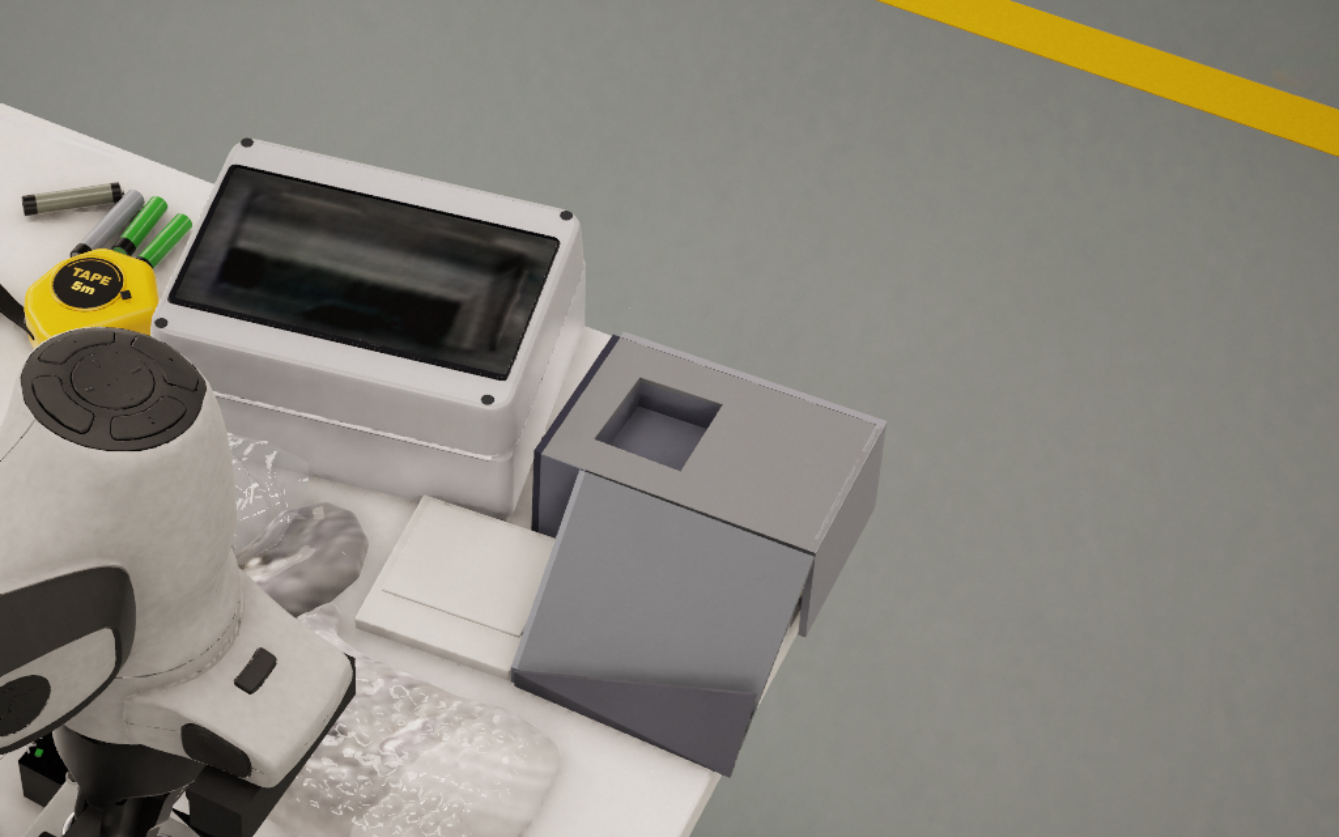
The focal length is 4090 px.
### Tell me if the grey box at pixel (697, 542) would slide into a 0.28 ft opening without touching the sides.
nope

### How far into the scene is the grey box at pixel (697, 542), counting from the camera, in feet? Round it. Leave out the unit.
6

